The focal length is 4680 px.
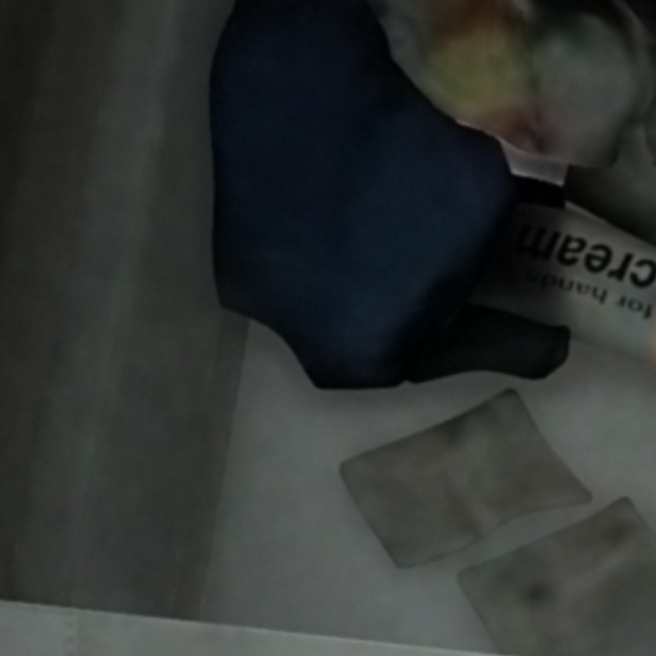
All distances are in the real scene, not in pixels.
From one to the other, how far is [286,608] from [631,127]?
0.471 feet

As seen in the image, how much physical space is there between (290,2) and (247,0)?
0.039ft

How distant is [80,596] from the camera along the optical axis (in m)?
1.076

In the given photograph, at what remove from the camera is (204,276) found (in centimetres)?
115.2

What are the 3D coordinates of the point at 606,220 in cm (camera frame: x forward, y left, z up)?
(114.2, -6.8, 2.6)

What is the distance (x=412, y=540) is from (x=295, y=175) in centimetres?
9.5

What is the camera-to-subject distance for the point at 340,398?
1159 mm

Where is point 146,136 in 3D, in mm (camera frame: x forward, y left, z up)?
(1116, 43, 46)

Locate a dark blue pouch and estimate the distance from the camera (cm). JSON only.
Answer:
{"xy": [427, 200], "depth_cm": 114.1}

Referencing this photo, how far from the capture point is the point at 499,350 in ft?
3.760

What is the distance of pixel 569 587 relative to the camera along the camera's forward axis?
112.9 centimetres

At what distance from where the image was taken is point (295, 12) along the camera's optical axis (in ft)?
3.812

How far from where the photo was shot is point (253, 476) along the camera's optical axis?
1.152m

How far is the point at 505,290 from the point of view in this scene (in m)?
1.146
